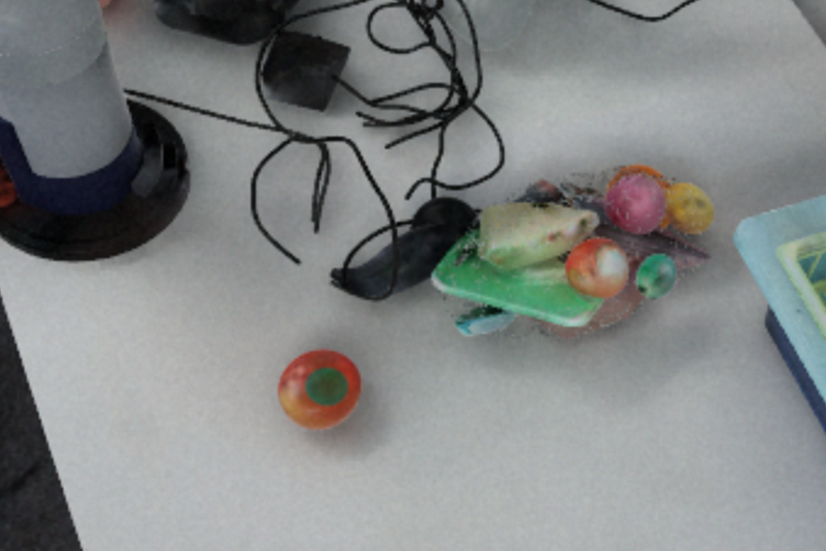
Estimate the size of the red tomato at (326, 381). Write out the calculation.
True size ≈ 6.1 cm
Opposite edges: (290, 418), (350, 358)
Size in the image = √((350 − 290)² + (418 − 358)²) = 85 px
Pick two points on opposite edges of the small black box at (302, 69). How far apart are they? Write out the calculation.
True size ≈ 6.1 cm
Opposite edges: (291, 104), (314, 36)
Size in the image = √((314 − 291)² + (104 − 36)²) = 72 px
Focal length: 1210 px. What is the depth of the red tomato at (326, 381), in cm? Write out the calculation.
Distance from the camera = focal length × true size ÷ size in the image = 1210 × 6.1 ÷ 85 = 86.8 cm
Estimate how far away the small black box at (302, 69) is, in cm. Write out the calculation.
Distance from the camera = focal length × true size ÷ size in the image = 1210 × 6.1 ÷ 72 = 102.5 cm
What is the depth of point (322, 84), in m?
1.012
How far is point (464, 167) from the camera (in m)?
1.033
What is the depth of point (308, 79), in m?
1.005
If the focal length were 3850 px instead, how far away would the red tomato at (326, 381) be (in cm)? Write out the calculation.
Distance from the camera = focal length × true size ÷ size in the image = 3850 × 6.1 ÷ 85 = 276.3 cm
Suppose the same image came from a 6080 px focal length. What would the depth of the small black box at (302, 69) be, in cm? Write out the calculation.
Distance from the camera = focal length × true size ÷ size in the image = 6080 × 6.1 ÷ 72 = 515.1 cm
